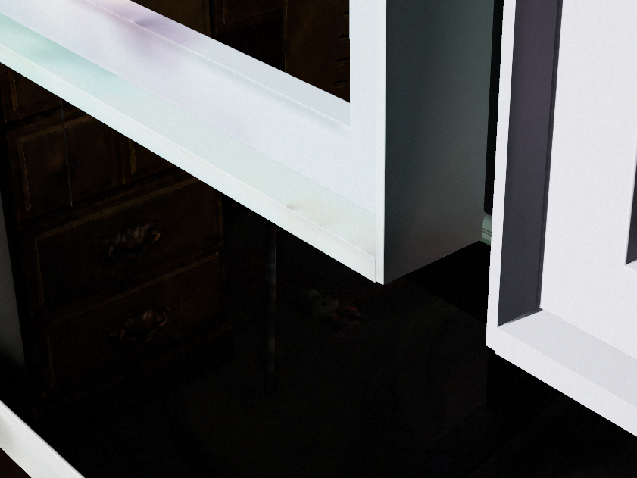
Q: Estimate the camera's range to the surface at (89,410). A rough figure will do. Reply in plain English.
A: The surface at (89,410) sits about 2.2 m away.
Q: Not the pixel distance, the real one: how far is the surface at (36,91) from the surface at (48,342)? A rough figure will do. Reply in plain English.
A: It's about 0.4 m.
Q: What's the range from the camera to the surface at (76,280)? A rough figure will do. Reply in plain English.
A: The depth is 2.1 m.
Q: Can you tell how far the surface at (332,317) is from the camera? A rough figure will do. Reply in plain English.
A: Depth: 2.4 m.
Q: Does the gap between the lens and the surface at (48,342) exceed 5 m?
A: Nope
